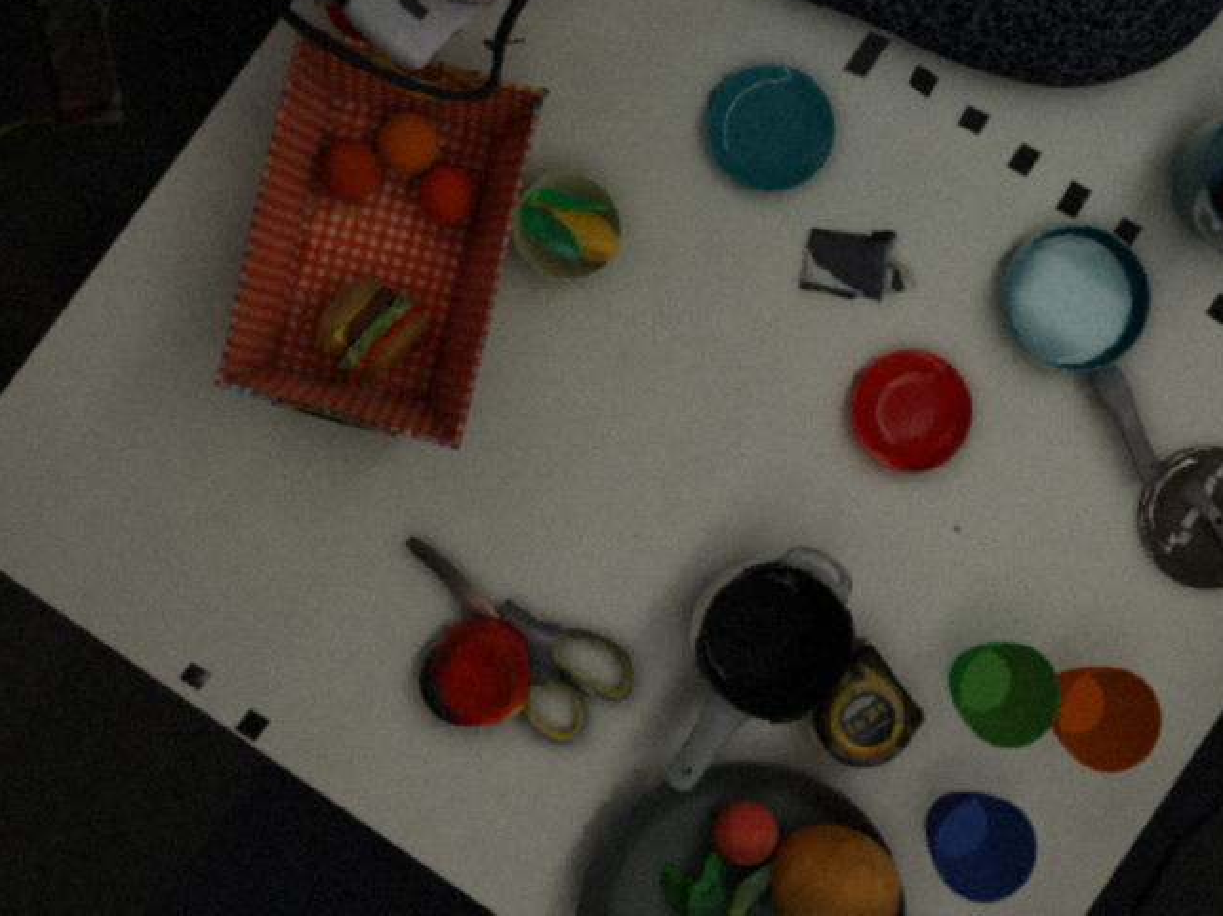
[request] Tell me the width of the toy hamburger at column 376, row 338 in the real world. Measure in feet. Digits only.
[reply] 0.2
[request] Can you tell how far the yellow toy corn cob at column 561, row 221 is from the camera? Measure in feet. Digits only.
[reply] 4.6
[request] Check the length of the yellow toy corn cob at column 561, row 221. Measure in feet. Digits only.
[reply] 0.3
